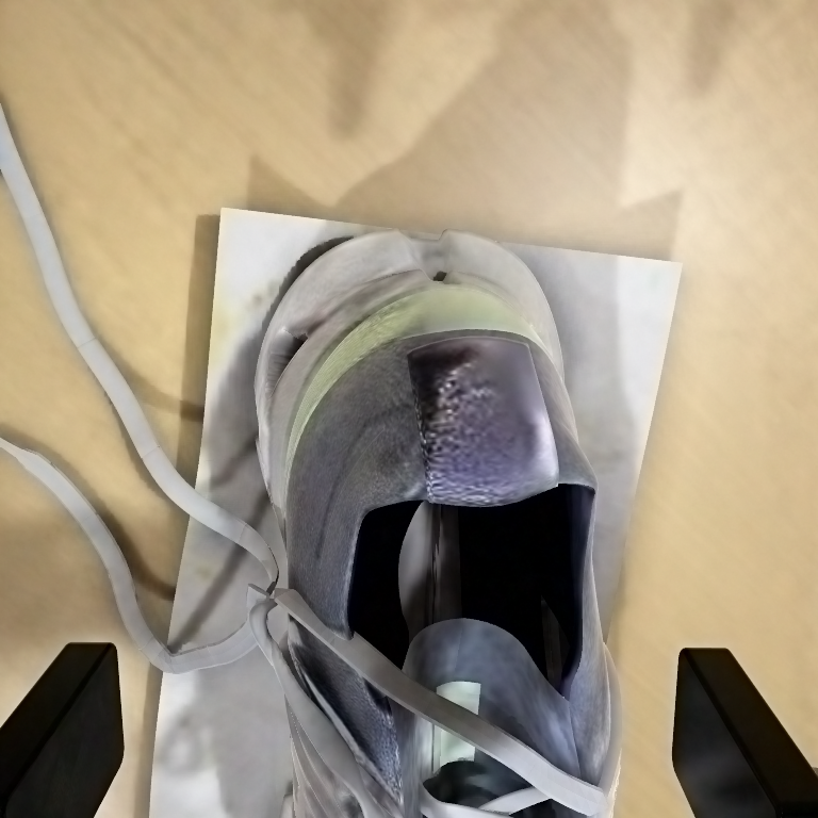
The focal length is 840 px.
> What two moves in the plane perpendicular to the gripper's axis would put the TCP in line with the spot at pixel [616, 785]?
Right: 0.047 m; down: 0.047 m.
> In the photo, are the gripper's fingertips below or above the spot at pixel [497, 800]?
Above.
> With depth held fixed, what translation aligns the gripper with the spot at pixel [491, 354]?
Right: 0.018 m; up: 0.049 m.
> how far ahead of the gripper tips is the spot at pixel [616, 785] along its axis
Around 0.030 m.
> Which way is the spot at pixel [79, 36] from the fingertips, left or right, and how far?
Left: 0.087 m.
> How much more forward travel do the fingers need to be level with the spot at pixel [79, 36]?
Around 0.114 m.
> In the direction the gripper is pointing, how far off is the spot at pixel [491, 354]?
Around 0.026 m.
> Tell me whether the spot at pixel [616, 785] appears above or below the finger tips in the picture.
Below.
